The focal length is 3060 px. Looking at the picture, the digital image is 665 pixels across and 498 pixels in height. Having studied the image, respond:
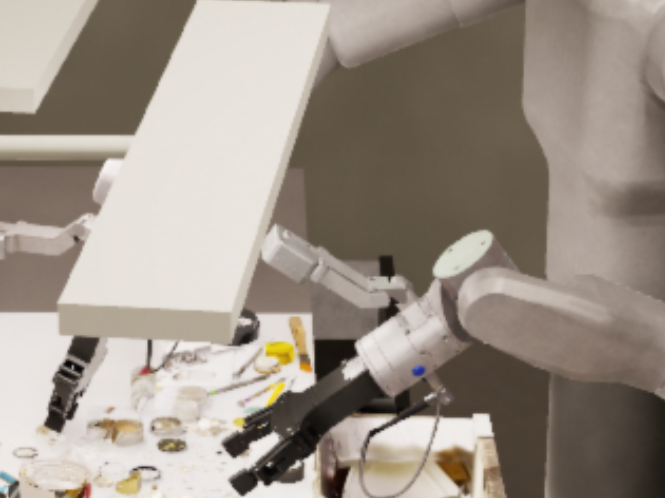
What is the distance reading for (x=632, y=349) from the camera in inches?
99.64

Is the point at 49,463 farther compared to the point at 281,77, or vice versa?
the point at 49,463

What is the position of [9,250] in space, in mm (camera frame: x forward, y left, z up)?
(2919, 308, -1)

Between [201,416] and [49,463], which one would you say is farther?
[201,416]

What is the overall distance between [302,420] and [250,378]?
0.575 meters

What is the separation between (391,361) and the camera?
2.554 m

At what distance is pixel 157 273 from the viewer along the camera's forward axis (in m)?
1.795

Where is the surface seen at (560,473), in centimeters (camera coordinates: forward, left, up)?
(302.1, -22.6, -22.2)

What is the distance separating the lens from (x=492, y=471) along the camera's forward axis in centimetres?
317.3

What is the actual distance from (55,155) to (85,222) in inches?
34.78

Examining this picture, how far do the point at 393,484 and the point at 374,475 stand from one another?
23mm

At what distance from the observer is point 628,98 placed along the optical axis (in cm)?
277.2

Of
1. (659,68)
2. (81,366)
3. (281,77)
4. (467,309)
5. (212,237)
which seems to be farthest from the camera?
(81,366)

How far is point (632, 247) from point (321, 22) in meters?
0.700

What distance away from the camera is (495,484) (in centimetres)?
314.5

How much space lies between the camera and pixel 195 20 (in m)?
2.255

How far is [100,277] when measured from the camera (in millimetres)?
1788

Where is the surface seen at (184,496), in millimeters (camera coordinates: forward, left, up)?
(2881, 140, -234)

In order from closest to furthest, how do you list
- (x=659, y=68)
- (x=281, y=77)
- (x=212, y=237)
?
(x=212, y=237) → (x=281, y=77) → (x=659, y=68)

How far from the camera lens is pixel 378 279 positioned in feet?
8.419

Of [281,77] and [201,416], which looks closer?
[281,77]

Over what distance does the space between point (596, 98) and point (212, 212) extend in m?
0.957

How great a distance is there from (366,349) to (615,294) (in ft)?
0.699
